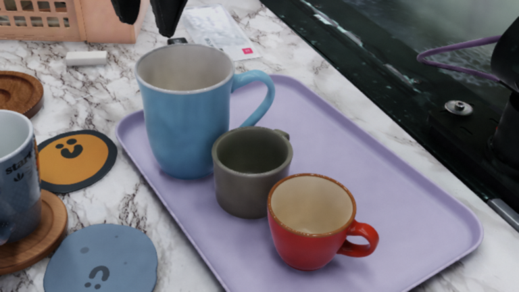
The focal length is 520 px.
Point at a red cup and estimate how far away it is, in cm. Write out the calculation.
Pixel: (319, 230)
Opposite edges: (308, 173), (331, 259)
Size in pixels = √((331 - 308)² + (259 - 173)²) = 89 px
Real size ≈ 6.8 cm
Depth = focal length × real size / size in pixels = 520 × 6.8 / 89 = 39.7 cm
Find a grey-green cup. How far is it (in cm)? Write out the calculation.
Pixel: (265, 151)
Opposite edges: (252, 125), (252, 219)
Size in pixels = 219 - 125 = 94 px
Real size ≈ 8.2 cm
Depth = focal length × real size / size in pixels = 520 × 8.2 / 94 = 45.4 cm
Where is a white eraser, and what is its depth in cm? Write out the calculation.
Pixel: (71, 59)
Opposite edges: (65, 59), (108, 57)
Size in pixels = √((108 - 65)² + (59 - 57)²) = 43 px
Real size ≈ 4.9 cm
Depth = focal length × real size / size in pixels = 520 × 4.9 / 43 = 59.3 cm
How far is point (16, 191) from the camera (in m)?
0.375
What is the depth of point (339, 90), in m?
0.623
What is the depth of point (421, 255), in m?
0.423
